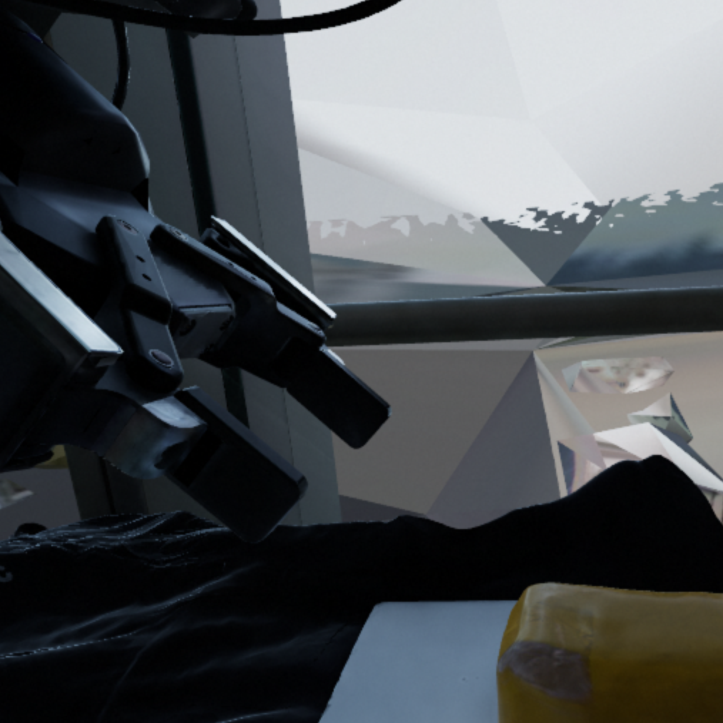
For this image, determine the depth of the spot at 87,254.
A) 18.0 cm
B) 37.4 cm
A
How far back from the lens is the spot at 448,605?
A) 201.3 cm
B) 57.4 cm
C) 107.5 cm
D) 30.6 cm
D
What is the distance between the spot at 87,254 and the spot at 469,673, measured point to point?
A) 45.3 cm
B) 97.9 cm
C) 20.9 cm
C
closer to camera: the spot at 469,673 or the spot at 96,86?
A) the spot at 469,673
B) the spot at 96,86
A
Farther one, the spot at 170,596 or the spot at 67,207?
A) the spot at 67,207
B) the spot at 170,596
B
